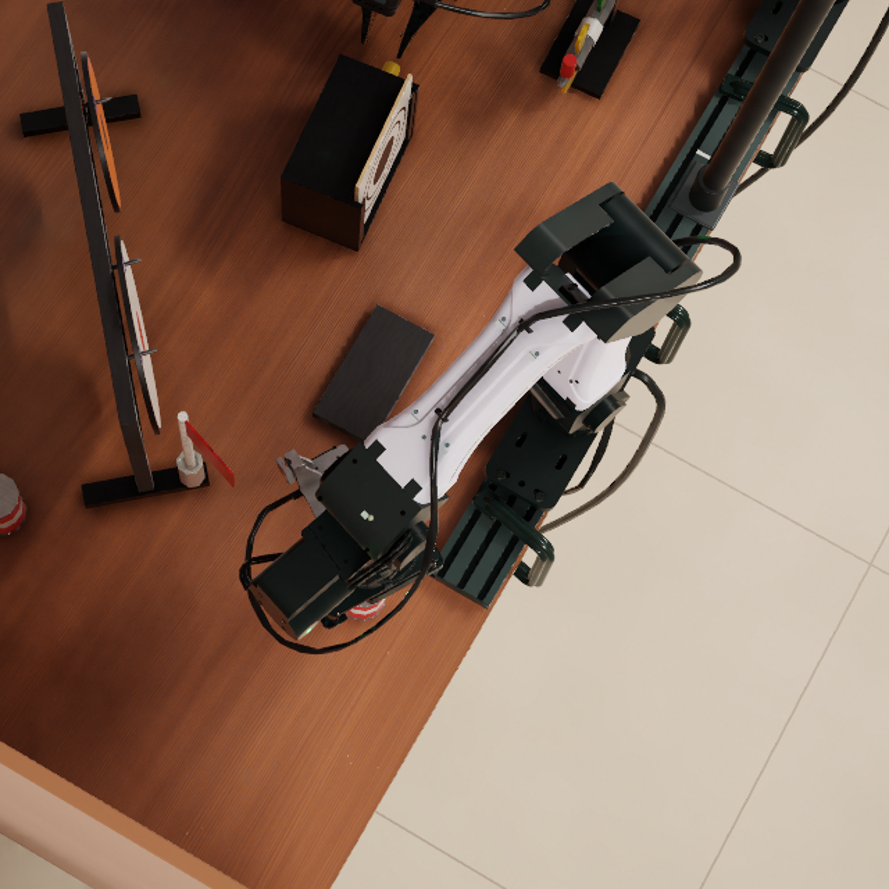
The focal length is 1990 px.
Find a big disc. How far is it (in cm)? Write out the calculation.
Pixel: (142, 363)
Opposite edges: (117, 234), (157, 434)
Apparent size = √((157 − 117)² + (434 − 234)²) = 204 px
True size ≈ 16.8 cm
Depth = focal length × true size / apparent size = 1990 × 16.8 / 204 = 163.9 cm
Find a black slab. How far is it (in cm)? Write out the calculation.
Pixel: (356, 413)
Opposite edges: (340, 431), (406, 320)
Apparent size = √((406 − 340)² + (431 − 320)²) = 129 px
True size ≈ 12.3 cm
Depth = focal length × true size / apparent size = 1990 × 12.3 / 129 = 189.7 cm
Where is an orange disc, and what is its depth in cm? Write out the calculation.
Pixel: (92, 88)
Opposite edges: (84, 51), (118, 212)
Apparent size = √((118 − 84)² + (212 − 51)²) = 165 px
True size ≈ 14.0 cm
Depth = focal length × true size / apparent size = 1990 × 14.0 / 165 = 168.8 cm
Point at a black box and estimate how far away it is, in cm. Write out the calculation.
Pixel: (320, 202)
Opposite edges: (310, 233), (386, 71)
Apparent size = √((386 − 310)² + (233 − 71)²) = 179 px
True size ≈ 16.3 cm
Depth = focal length × true size / apparent size = 1990 × 16.3 / 179 = 181.2 cm
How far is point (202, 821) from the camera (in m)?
1.693
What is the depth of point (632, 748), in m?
2.499
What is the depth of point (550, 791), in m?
2.482
